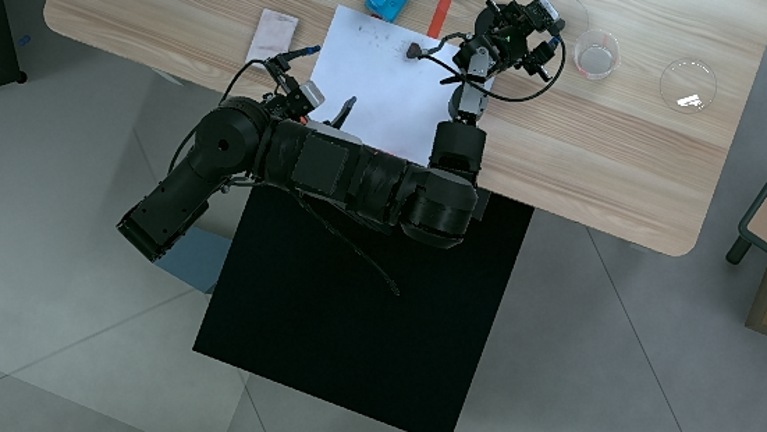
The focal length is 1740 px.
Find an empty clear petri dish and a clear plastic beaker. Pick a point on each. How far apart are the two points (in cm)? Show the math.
Empty clear petri dish: pixel (685, 92), depth ≈ 292.1 cm
Clear plastic beaker: pixel (592, 63), depth ≈ 293.9 cm
Difference in the image plane ≈ 16.3 cm
Depth difference = 293.9 − 292.1 = 1.8 cm
Straight-line distance = √(difference in the image plane² + depth difference²) = √(16.3² + 1.8²) = 16.4 cm
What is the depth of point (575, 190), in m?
2.928
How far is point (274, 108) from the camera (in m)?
2.718
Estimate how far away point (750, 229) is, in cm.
287.7
